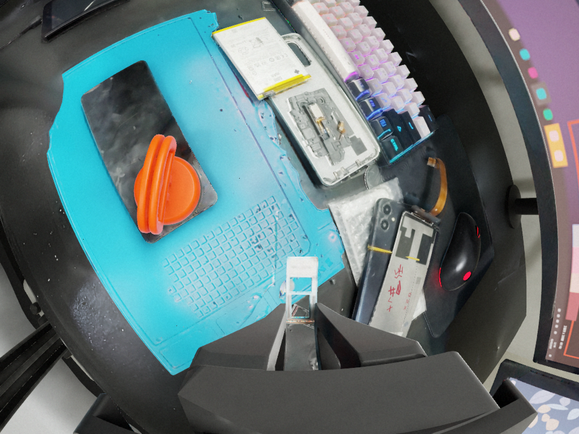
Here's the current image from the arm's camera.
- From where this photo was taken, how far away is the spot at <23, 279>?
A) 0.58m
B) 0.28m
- A
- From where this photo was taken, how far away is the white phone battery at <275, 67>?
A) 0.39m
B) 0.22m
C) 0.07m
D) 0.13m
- B
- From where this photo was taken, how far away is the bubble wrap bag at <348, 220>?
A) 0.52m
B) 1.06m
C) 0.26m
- C
